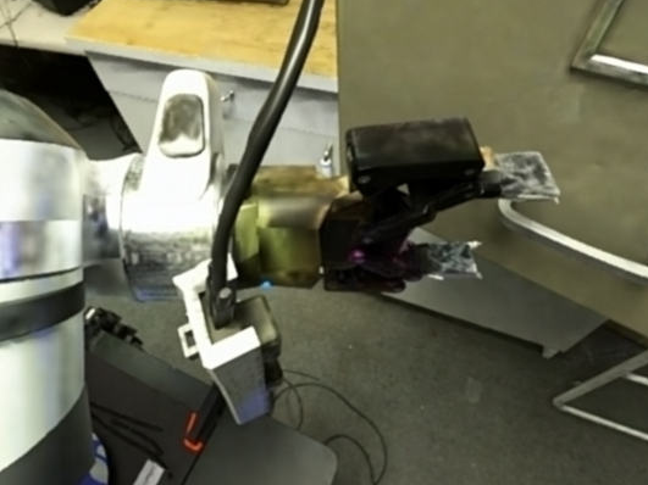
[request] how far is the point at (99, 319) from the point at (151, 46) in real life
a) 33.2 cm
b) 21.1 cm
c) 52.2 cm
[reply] c)
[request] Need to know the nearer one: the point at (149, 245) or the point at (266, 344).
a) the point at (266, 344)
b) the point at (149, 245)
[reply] a)
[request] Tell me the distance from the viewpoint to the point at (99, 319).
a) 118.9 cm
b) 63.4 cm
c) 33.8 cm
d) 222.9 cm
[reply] b)
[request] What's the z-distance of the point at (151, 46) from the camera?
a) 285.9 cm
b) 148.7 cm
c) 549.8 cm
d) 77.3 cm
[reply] d)
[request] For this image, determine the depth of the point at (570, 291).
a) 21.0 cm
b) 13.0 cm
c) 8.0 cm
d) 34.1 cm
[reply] d)
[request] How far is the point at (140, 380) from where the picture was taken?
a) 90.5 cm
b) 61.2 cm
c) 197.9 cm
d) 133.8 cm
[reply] b)
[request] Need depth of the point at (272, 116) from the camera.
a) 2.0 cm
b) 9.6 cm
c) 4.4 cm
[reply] b)
